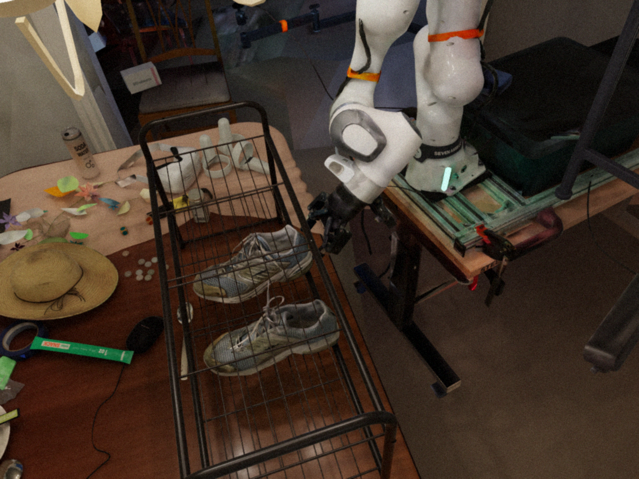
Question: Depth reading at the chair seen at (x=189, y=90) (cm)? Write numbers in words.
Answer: two hundred fifty-seven centimetres

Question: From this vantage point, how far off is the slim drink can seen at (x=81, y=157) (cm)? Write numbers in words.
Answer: one hundred fifty-five centimetres

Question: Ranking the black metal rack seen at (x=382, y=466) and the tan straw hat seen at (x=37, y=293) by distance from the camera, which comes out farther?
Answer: the tan straw hat

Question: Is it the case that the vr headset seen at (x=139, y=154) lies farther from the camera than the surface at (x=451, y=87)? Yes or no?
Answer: yes

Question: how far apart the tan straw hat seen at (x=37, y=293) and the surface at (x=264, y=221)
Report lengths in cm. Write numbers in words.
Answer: sixty centimetres

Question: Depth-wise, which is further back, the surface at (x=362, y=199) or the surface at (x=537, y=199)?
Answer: the surface at (x=537, y=199)

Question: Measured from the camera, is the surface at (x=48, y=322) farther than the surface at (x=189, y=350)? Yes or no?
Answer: yes

